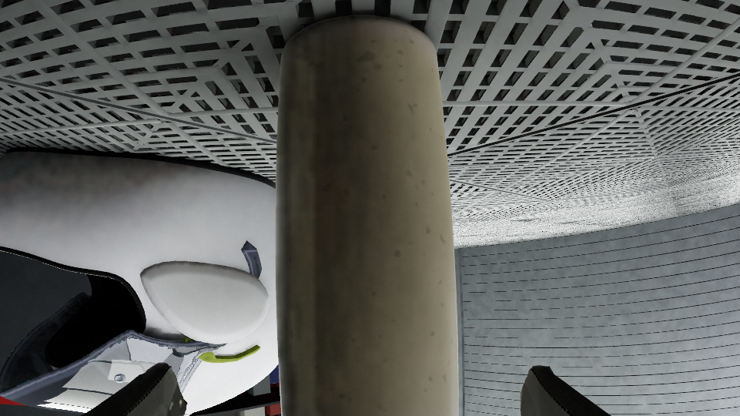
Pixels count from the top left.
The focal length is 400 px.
the cream cylindrical bottle at 376,317 observed depth (m): 0.10
TCP centering move for the cream cylindrical bottle at 376,317 (m; positive means right and up): [+0.01, +0.01]
range to the surface at 109,47 from gripper tips (m): 0.15
fingertip-to-surface at 11,169 lateral offset (m; positive means right): -0.27
the surface at 11,169 axial distance ahead of gripper (m): 0.15
